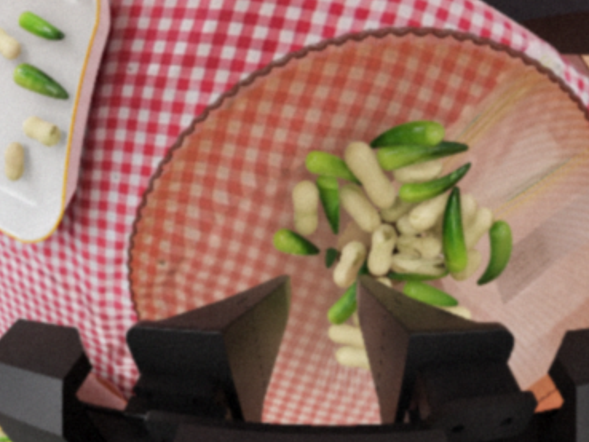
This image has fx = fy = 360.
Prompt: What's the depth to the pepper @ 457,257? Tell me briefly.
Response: The pepper @ 457,257 has a depth from the camera of 20.0 centimetres.

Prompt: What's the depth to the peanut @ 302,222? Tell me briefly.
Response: The peanut @ 302,222 has a depth from the camera of 21.1 centimetres.

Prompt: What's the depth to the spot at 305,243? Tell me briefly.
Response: The spot at 305,243 has a depth from the camera of 22.4 centimetres.

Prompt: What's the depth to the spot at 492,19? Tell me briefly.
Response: The spot at 492,19 has a depth from the camera of 17.5 centimetres.

